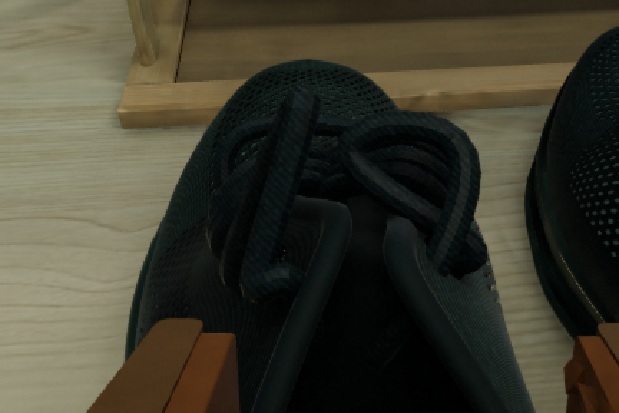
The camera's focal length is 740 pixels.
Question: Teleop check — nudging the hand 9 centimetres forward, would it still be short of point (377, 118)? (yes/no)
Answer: no

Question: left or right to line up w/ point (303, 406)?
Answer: To center on point (303, 406), the arm must translate left.

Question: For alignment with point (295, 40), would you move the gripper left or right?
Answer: Relative to the gripper, point (295, 40) is on the left.

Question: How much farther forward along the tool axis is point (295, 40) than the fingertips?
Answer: In the gripper's forward direction, the gap from the tips to point (295, 40) measures 30.2 centimetres.

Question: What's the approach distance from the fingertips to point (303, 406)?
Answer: Point (303, 406) lies ahead of the gripper tips, along the gripper axis, by 4.2 centimetres.

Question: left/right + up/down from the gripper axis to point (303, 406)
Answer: The sideways and vertical offset from the gripper's axis to point (303, 406) is 1.3 centimetres to the left and 2.9 centimetres down.

